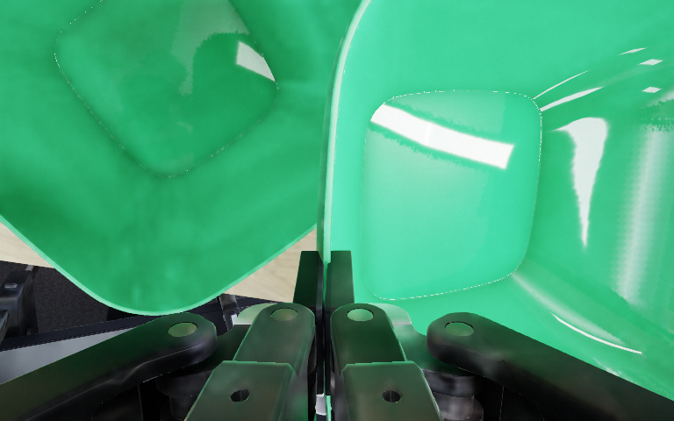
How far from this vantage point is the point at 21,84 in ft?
0.790

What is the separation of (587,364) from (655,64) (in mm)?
188

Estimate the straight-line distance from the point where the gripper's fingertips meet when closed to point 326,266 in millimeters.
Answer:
15

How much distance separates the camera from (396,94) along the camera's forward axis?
207mm

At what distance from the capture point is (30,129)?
239 millimetres

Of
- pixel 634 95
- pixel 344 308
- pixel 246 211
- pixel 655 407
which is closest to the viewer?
pixel 655 407

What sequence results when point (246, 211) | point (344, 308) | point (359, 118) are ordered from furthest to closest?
point (246, 211)
point (359, 118)
point (344, 308)

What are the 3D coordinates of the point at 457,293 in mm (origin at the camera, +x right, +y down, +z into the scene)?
(64, 44, 250)

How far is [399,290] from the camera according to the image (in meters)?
0.236

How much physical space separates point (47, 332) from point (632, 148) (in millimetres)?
470

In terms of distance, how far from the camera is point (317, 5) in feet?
0.850

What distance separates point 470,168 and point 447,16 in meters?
0.085

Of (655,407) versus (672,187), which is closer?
(655,407)

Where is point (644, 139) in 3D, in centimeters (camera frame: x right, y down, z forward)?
(14.5, -3.4, 22.3)

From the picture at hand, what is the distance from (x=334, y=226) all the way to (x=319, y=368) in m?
0.083

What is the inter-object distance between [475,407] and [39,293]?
1275mm

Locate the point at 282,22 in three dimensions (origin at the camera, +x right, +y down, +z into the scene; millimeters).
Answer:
(-32, -110, 278)

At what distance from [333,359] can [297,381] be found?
20 mm

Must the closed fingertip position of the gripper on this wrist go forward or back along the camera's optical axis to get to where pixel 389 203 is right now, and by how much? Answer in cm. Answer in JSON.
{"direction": "forward", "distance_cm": 8.1}

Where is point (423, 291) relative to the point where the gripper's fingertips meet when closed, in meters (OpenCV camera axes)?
(0.047, 0.020, 0.102)

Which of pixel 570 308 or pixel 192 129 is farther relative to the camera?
pixel 192 129

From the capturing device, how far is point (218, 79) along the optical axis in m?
0.291

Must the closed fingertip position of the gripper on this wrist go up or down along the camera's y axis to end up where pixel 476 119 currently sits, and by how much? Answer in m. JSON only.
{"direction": "up", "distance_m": 0.065}

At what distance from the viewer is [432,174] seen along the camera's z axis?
0.226 m

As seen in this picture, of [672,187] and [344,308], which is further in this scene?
[672,187]

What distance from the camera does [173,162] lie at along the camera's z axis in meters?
0.296

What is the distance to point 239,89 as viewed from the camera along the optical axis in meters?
0.297
